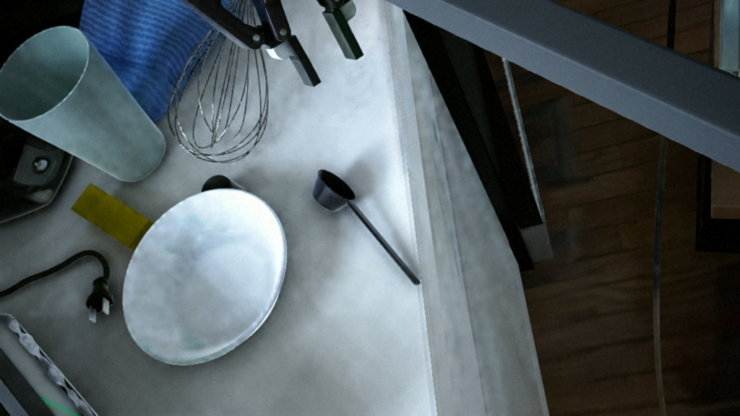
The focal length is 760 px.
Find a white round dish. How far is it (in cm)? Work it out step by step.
Location: (196, 271)
Edges: (137, 344), (272, 209)
Apparent size = sqrt((272 - 137)^2 + (344 - 209)^2) = 191 px
Actual size: about 13.8 cm
Depth = focal length * actual size / apparent size = 760 * 13.8 / 191 = 54.9 cm
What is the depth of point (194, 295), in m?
0.593
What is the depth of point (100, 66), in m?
0.584
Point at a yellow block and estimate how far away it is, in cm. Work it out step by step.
Location: (115, 217)
Edges: (102, 230), (121, 202)
Apparent size = sqrt((121 - 102)^2 + (230 - 202)^2) = 34 px
Actual size: about 2.7 cm
Depth = focal length * actual size / apparent size = 760 * 2.7 / 34 = 60.4 cm
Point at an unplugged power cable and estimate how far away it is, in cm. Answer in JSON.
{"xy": [96, 304], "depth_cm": 60.4}
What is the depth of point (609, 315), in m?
1.390
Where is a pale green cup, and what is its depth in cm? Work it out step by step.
Location: (37, 86)
Edges: (9, 57), (164, 139)
Apparent size = sqrt((164 - 9)^2 + (139 - 57)^2) = 175 px
Actual size: about 13.8 cm
Depth = focal length * actual size / apparent size = 760 * 13.8 / 175 = 59.9 cm
